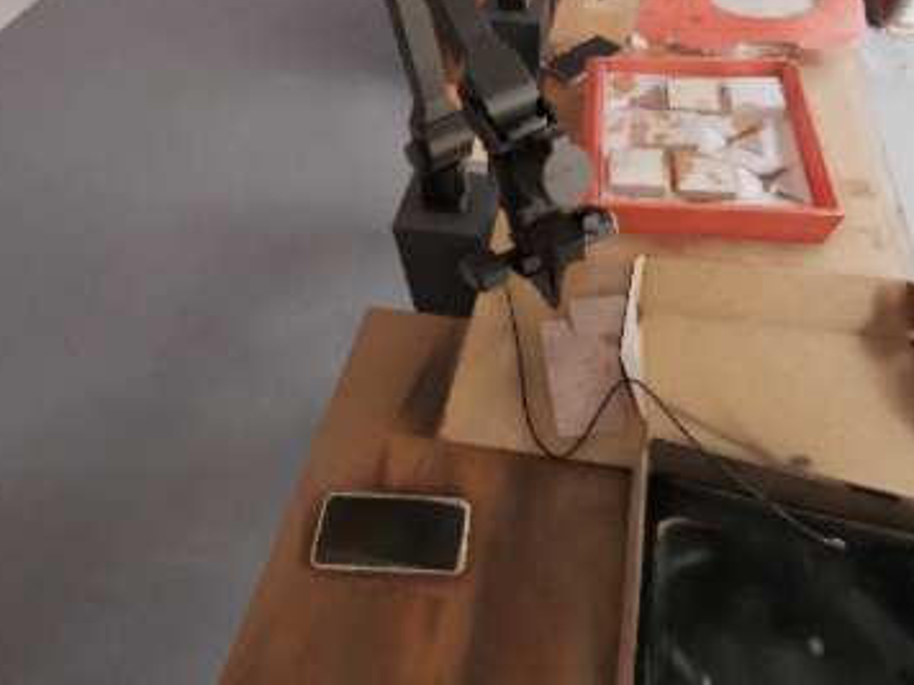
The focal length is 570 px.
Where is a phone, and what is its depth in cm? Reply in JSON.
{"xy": [368, 519], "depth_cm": 62.1}
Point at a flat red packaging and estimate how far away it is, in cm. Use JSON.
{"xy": [794, 6], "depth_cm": 118.5}
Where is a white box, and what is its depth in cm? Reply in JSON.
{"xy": [702, 180], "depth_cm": 84.4}
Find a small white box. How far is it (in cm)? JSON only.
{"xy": [704, 96], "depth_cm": 97.0}
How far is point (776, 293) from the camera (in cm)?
77.1
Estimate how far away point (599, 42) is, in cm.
114.6
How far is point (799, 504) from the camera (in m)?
0.62
